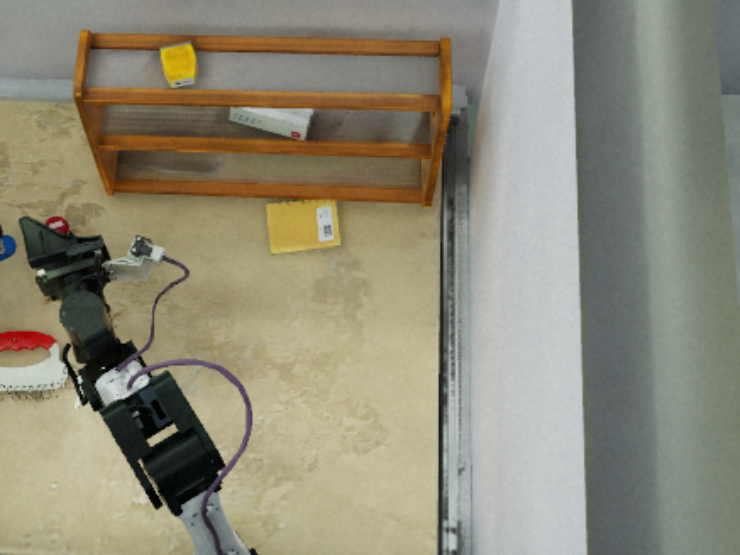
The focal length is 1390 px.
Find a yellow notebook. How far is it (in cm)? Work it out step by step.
Position in the image: (285, 222)
Opposite edges: (269, 228), (338, 221)
Size in pixels = √((338 - 269)² + (228 - 221)²) = 69 px
True size ≈ 10.2 cm
Distance from the camera = focal length · true size / size in pixels = 1390 · 10.2 / 69 = 205.5 cm
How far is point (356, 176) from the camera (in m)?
2.068
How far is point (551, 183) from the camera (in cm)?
122.6
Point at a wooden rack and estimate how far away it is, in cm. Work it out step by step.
Position in the image: (392, 120)
Opposite edges: (78, 114), (448, 122)
Size in pixels = √((448 - 78)² + (122 - 114)²) = 370 px
True size ≈ 49.5 cm
Distance from the camera = focal length · true size / size in pixels = 1390 · 49.5 / 370 = 186.0 cm
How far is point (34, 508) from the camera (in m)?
1.901
